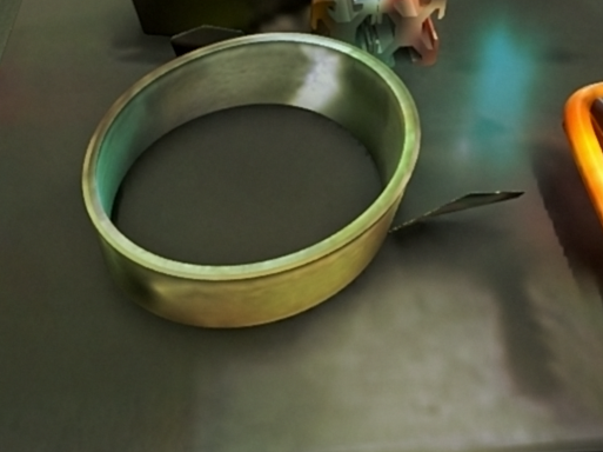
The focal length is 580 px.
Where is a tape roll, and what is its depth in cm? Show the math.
Position in the image: (265, 292)
Opposite edges: (95, 232), (419, 124)
Apparent size = sqrt((419 - 95)^2 + (232 - 124)^2) = 342 px
Physical size ≈ 7.8 cm
Depth = focal length * physical size / apparent size = 580 * 7.8 / 342 = 13.2 cm
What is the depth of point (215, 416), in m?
0.126
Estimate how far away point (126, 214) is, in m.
0.163
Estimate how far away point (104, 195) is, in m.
0.153
